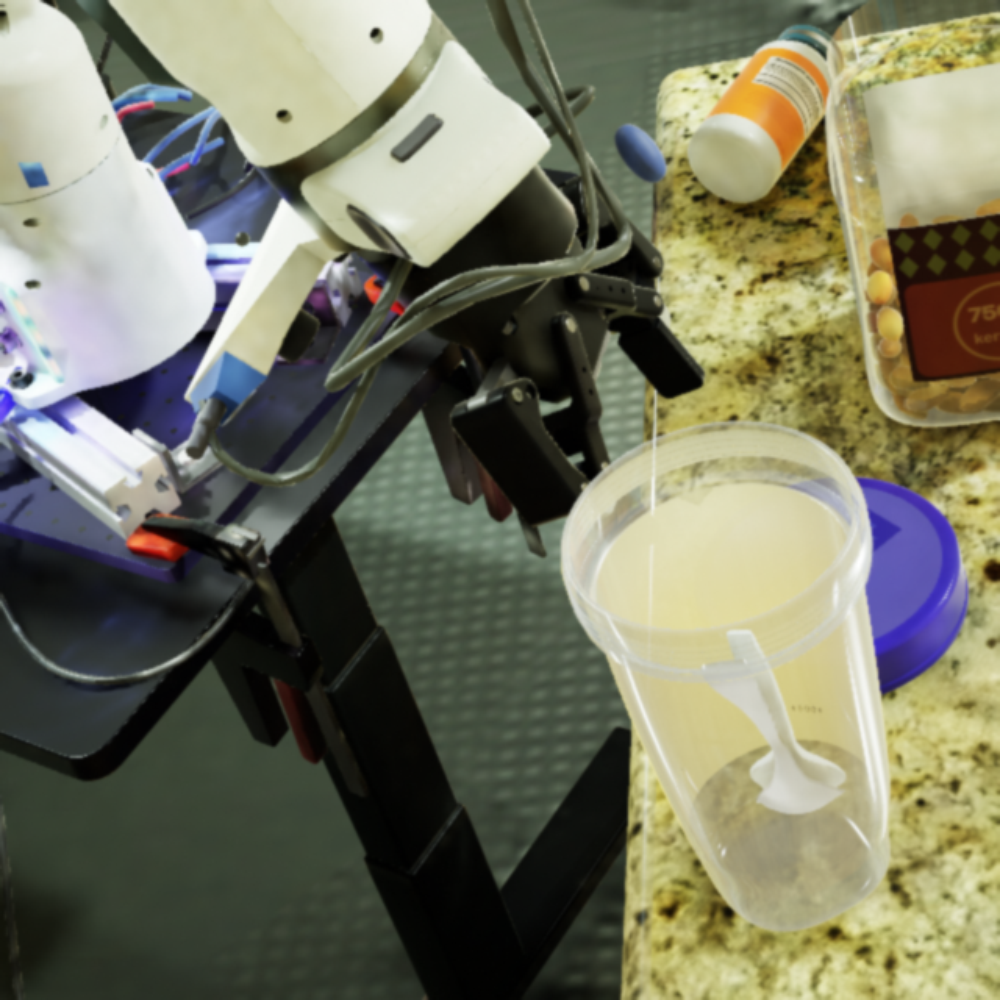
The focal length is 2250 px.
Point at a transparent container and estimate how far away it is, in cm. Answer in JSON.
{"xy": [783, 760], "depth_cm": 76.2}
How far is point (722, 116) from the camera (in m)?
1.169
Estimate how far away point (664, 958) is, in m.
0.855
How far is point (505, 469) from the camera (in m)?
0.855
